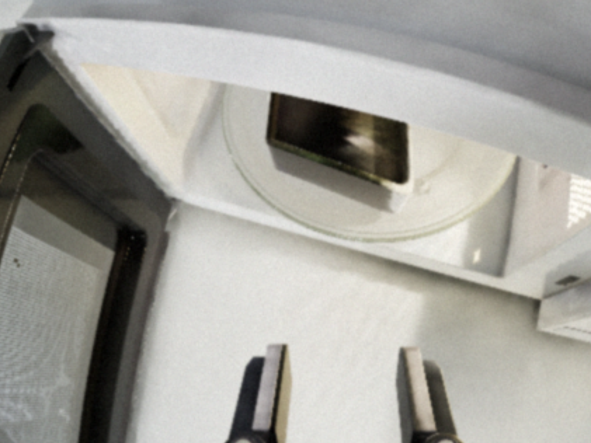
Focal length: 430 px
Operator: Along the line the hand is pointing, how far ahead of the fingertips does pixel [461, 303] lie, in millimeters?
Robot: 183
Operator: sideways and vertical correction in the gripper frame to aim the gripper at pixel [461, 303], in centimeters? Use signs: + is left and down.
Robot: [-10.4, 11.8]
